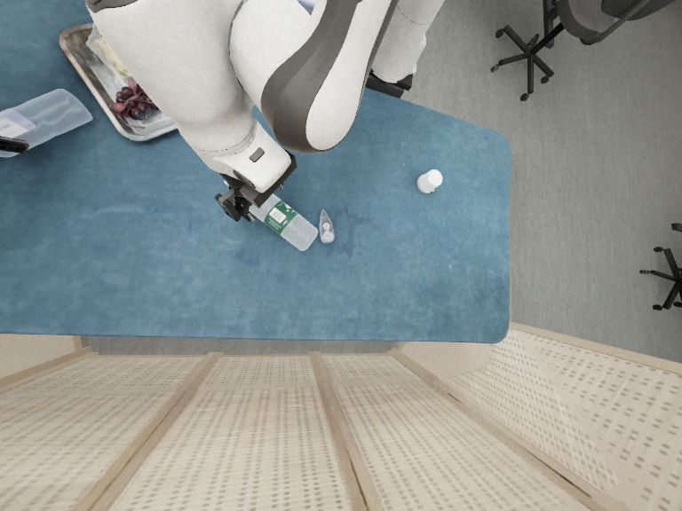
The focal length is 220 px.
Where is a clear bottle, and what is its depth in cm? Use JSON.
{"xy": [288, 226], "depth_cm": 46.1}
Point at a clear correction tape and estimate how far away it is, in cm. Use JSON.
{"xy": [329, 232], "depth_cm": 53.4}
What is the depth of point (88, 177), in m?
0.430
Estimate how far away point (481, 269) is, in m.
0.665
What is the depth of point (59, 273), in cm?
40.5
